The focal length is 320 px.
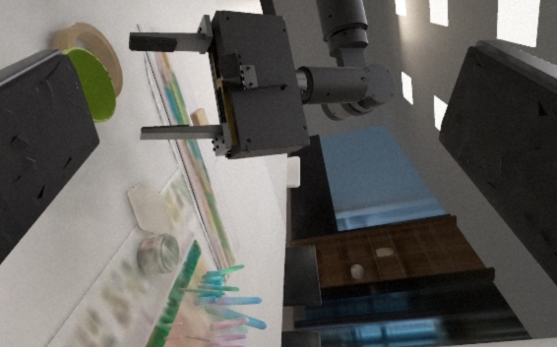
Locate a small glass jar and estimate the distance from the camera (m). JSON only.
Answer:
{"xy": [155, 251], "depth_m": 0.431}

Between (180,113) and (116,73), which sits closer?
(116,73)

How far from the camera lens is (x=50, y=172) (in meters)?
0.063

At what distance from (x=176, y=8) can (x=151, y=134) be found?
2.009 feet

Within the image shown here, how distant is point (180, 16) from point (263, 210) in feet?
2.503

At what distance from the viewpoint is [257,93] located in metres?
0.334

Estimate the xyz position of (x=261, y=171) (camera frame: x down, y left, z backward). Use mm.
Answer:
(-11, 81, -1388)

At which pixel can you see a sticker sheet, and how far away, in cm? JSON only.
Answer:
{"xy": [118, 297], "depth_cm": 39.0}

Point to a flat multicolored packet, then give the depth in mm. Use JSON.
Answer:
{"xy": [200, 334], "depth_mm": 563}

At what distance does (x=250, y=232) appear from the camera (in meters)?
1.035

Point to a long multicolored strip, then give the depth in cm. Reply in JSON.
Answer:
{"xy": [196, 169], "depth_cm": 67.7}

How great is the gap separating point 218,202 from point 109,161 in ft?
1.294

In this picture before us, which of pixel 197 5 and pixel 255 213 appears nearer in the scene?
pixel 197 5

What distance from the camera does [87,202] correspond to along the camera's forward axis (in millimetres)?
366

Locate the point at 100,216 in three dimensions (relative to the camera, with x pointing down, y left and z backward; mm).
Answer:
(52, 219, -385)

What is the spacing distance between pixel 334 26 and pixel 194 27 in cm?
55.7

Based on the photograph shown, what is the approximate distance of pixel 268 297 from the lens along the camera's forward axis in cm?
110.0

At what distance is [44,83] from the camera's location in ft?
0.198

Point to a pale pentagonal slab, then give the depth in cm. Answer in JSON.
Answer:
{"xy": [157, 213], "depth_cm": 49.8}

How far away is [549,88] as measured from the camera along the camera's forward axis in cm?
5.1

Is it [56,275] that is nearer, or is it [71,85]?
[71,85]

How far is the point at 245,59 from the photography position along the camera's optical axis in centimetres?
33.4
